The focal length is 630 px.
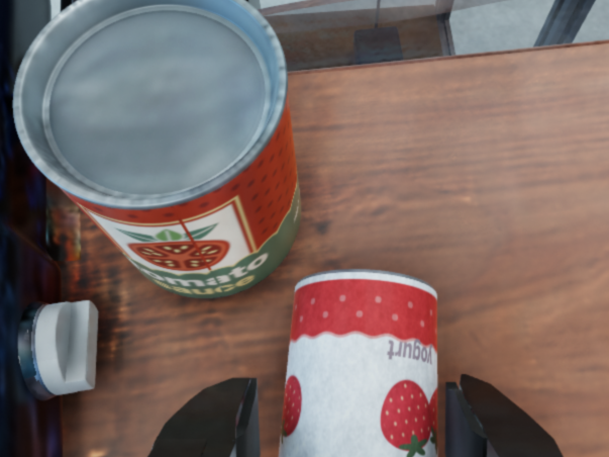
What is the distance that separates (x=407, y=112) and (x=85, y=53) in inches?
4.87

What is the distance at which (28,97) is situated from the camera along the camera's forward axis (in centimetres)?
15.8

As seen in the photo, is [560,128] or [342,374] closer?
[342,374]

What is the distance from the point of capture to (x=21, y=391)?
183 mm

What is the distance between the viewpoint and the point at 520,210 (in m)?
0.227

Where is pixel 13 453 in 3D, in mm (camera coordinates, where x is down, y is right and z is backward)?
(60, -78, -173)

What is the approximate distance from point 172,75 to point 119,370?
0.103 metres

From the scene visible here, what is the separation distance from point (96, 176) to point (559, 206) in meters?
0.161

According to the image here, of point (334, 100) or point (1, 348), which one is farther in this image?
point (334, 100)

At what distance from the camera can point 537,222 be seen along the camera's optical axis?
22.5cm

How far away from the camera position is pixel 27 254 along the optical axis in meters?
0.201

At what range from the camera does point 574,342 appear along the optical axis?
20.9 centimetres

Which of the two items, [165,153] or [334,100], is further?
[334,100]

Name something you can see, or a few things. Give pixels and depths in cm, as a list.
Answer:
- red tomato sauce can (173, 193): 15.2 cm
- stove knob (67, 368): 19.0 cm

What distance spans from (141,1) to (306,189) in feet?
0.295

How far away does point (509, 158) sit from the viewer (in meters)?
0.235

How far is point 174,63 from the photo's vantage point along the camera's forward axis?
0.542ft

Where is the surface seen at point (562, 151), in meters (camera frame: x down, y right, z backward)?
(-0.029, 0.098, -0.235)
